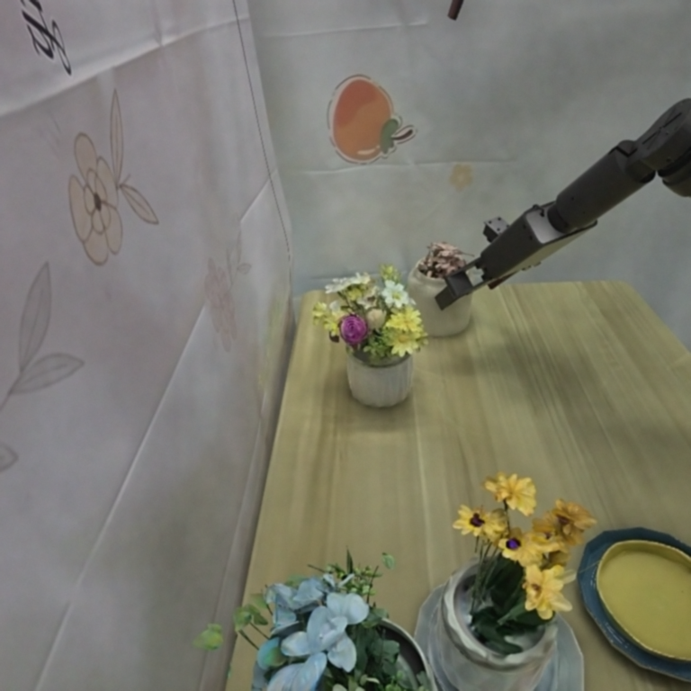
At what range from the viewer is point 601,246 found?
0.958 meters

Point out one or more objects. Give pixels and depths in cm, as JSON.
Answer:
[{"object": "ribbed flowerpot", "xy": [368, 373], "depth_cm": 67.0}]

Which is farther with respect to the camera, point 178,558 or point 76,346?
point 178,558

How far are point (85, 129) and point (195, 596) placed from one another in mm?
346

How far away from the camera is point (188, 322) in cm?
43.9

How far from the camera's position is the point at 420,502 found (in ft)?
1.915

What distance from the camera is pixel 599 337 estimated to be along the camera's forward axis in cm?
80.2

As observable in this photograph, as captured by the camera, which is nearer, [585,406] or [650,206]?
[585,406]

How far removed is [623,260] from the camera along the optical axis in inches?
38.69

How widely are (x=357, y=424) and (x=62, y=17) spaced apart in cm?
52.3

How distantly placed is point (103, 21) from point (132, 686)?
0.401m

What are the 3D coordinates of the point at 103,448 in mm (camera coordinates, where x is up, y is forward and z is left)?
(-57, 291, 135)

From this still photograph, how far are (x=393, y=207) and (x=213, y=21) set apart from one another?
1.363 ft

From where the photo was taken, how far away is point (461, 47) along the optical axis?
0.745m

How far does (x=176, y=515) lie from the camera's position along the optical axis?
39.4cm

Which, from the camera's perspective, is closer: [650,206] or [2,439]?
[2,439]

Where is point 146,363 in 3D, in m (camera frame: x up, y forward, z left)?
(-0.012, 0.350, 0.133)

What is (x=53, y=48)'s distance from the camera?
0.254m
